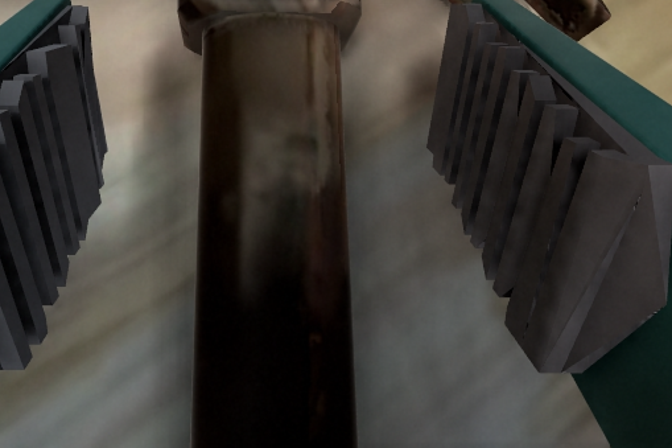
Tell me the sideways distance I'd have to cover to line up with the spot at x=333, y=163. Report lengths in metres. right by 0.011 metres
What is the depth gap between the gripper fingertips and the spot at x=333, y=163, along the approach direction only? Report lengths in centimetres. approximately 0.6 centimetres
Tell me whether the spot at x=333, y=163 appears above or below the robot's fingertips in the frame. below
